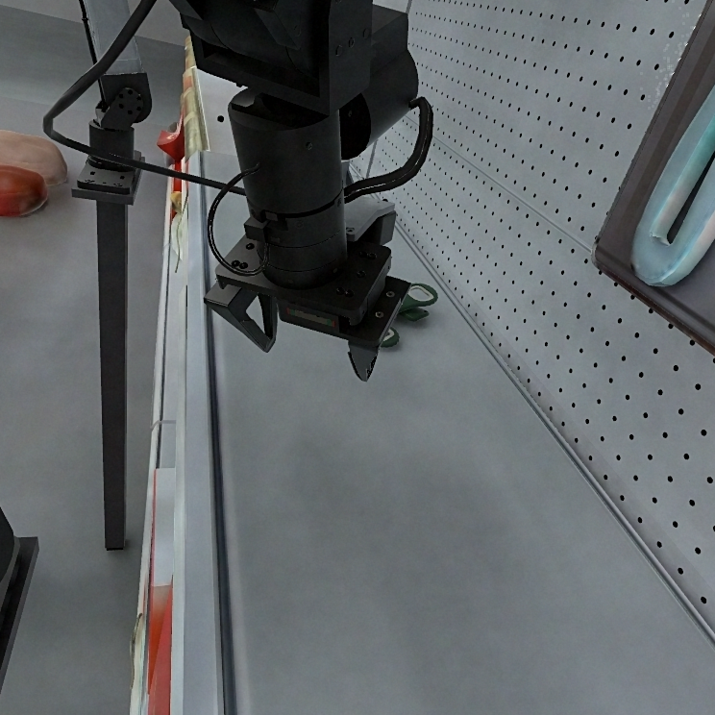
What's the z-distance of the spot at pixel (203,142) from the camera?
A: 383 cm
B: 212 cm
C: 64 cm
D: 117 cm
=> D: 117 cm
I want to know how far the spot at pixel (524,495) is from the camera.
A: 203 cm
B: 47 cm
C: 98 cm
=> B: 47 cm
Could you work out the distance between the spot at pixel (524,495) and the spot at pixel (149,383)?
A: 162 cm
B: 57 cm
C: 96 cm
D: 274 cm
=> A: 162 cm
How far is the spot at pixel (149,383) from me, looking through this camera?
A: 117 cm
B: 186 cm
=> B: 186 cm
From this vantage point, how far off is the spot at pixel (50,694)?
A: 105 cm
B: 55 cm
=> A: 105 cm
